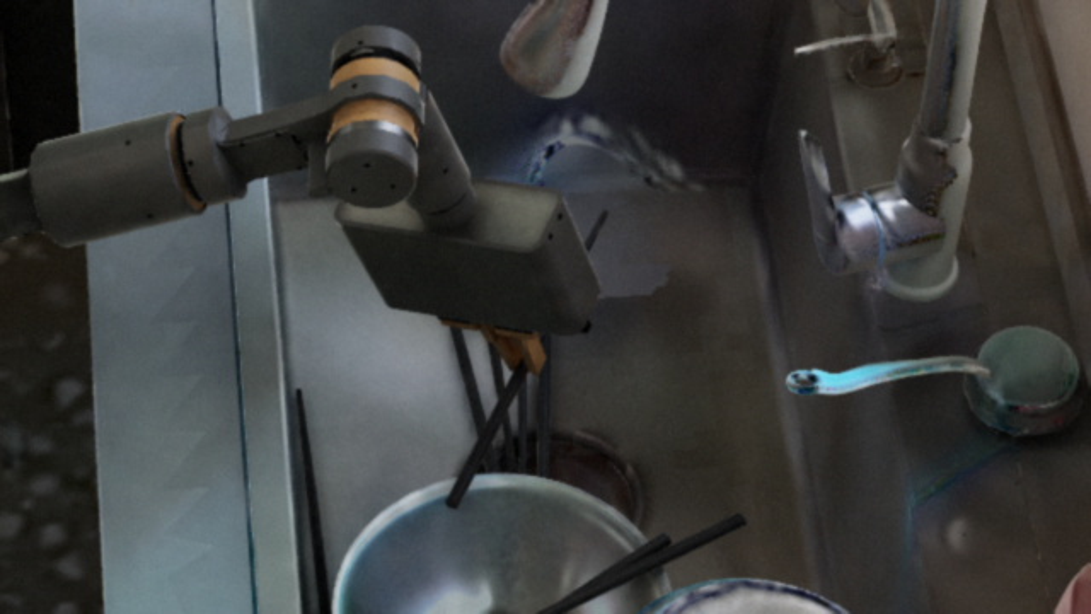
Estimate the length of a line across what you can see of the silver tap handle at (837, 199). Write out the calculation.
Real size: about 3.2 cm
Endpoints: (809, 205), (862, 195)
Size in pixels = sqrt((862 - 809)^2 + (205 - 195)^2) = 54 px
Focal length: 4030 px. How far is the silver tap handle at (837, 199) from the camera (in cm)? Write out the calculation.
Distance from the camera = focal length * real size / size in pixels = 4030 * 3.2 / 54 = 238.8 cm
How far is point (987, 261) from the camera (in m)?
2.472
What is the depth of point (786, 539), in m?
2.584
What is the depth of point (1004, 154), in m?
2.530
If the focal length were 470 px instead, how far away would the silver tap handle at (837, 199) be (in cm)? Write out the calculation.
Distance from the camera = focal length * real size / size in pixels = 470 * 3.2 / 54 = 27.9 cm
